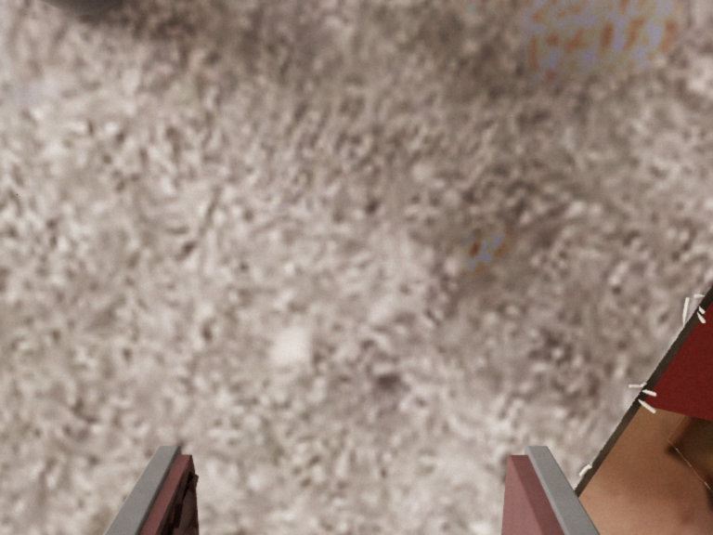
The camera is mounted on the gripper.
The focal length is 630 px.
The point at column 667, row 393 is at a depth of 697 millimetres.
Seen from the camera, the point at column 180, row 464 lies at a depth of 94 millimetres.
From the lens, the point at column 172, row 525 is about 85 millimetres away.
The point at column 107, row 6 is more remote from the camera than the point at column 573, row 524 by 47 millimetres.
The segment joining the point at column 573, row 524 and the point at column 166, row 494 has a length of 55 millimetres.
